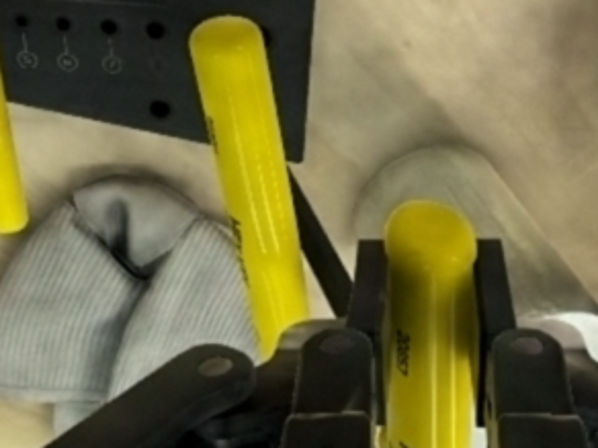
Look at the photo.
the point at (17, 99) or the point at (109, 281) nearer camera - the point at (17, 99)
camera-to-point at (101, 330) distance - 0.46 m
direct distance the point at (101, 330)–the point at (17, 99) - 0.15 m
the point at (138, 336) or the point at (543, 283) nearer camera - the point at (543, 283)
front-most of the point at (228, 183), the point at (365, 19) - the point at (228, 183)
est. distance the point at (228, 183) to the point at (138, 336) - 0.26 m
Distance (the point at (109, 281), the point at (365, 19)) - 0.19 m
